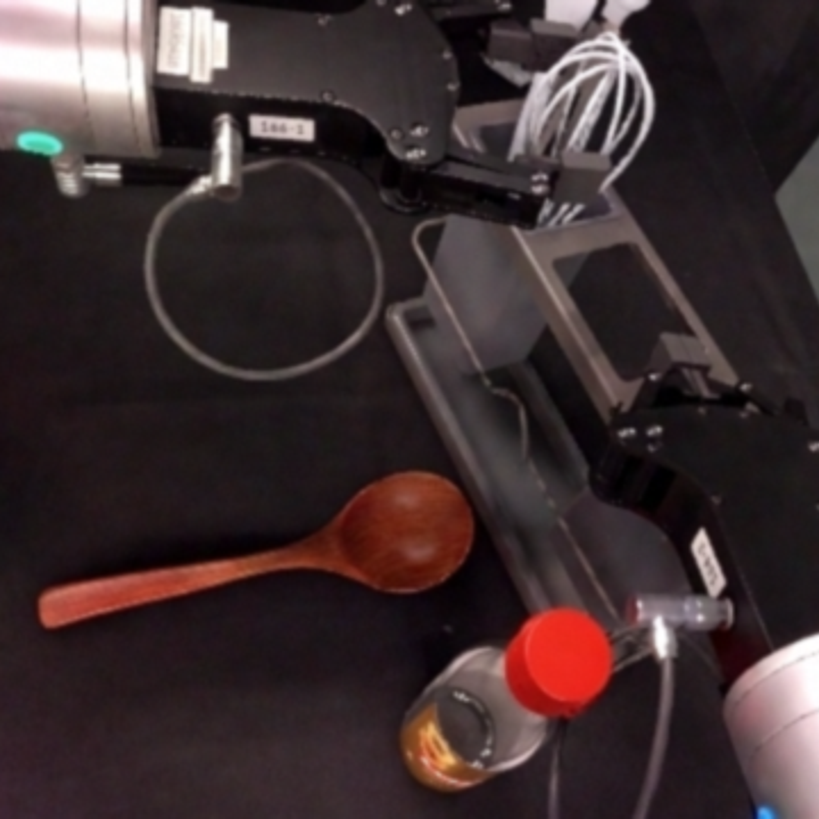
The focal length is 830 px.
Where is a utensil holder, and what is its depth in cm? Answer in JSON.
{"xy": [533, 265], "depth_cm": 33.7}
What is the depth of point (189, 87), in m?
0.255
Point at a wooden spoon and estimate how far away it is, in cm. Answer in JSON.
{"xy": [392, 519], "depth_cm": 43.3}
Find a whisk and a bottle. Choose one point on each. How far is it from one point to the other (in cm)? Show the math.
Whisk: at (622, 60), depth ≈ 28.4 cm
Bottle: at (531, 690), depth ≈ 25.0 cm
Gap in the image plane ≈ 20.7 cm
Depth gap = 28.4 − 25.0 = 3.4 cm
Straight-line distance = √(gap in the image plane² + depth gap²) = √(20.7² + 3.4²) = 21.0 cm
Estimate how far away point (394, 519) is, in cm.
43.3
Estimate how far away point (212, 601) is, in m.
0.392
